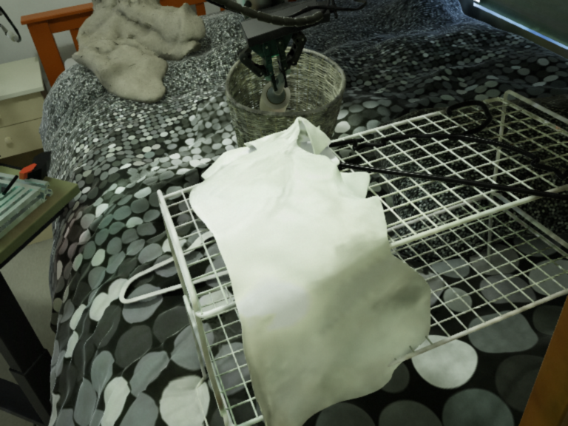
Estimate depth: the blanket at x=128, y=72. Use mm. Tell me briefly.
Answer: Estimated at 1707 mm.
Is the surface at x=462, y=316 farther from the camera than the surface at x=52, y=214? Return a boolean.
Answer: False
Please tell me the depth of the white cloth at x=316, y=293 as seen from the camera. Use mm. Tell me briefly.
Answer: 549 mm or so.
How far into the scene is the surface at x=223, y=132, counting from the camera, in mm? Answer in a sentence.
Answer: I'd estimate 1499 mm.
Report the depth value at the white clothes hanger at x=178, y=287. Use mm. Answer in a sentence.
Answer: Its depth is about 1042 mm.
Need the closer of the white wire rack at x=515, y=313 and the surface at x=441, y=132 to the camera. Answer in a sentence.
Answer: The white wire rack at x=515, y=313 is the nearer one.
I need the actual distance from the white cloth at x=316, y=293 to the white wire rack at x=515, y=313, not the on-screen one. Use mm. Tell me briefly.
Answer: Estimated: 336 mm.
Quick one: the surface at x=132, y=180 or the surface at x=160, y=297, which is farther out from the camera? Answer in a sentence.
Answer: That would be the surface at x=132, y=180.
